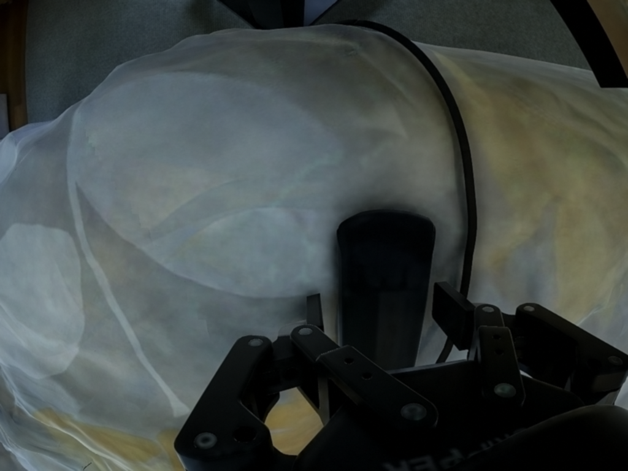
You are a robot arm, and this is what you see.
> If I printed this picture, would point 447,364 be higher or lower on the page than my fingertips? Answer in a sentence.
In the picture, point 447,364 appears lower than the fingertips.
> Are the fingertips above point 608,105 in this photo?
No.
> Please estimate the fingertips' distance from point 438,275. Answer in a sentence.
The distance separating point 438,275 from the fingertips is 1.7 inches.
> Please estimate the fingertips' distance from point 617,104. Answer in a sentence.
The distance separating point 617,104 from the fingertips is 9.9 inches.
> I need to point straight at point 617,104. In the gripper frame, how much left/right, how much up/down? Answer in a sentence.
The sideways and vertical offset from the gripper's axis to point 617,104 is 8.2 inches right and 5.5 inches up.
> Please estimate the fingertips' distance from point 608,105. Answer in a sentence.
The distance separating point 608,105 from the fingertips is 9.4 inches.
